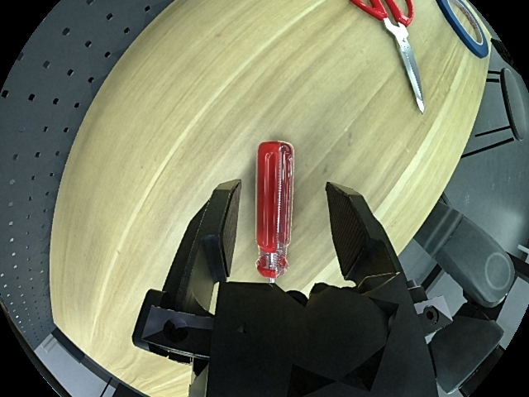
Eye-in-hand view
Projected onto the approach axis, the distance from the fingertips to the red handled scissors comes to 6.0 centimeters.
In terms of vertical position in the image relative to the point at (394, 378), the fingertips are further up.
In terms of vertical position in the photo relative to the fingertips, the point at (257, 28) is further up.
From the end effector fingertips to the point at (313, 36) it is 11.3 centimeters.
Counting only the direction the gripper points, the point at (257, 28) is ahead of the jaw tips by 6.7 centimeters.
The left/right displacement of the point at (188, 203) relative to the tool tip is 6.3 centimeters to the left.
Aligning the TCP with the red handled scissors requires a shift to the right.
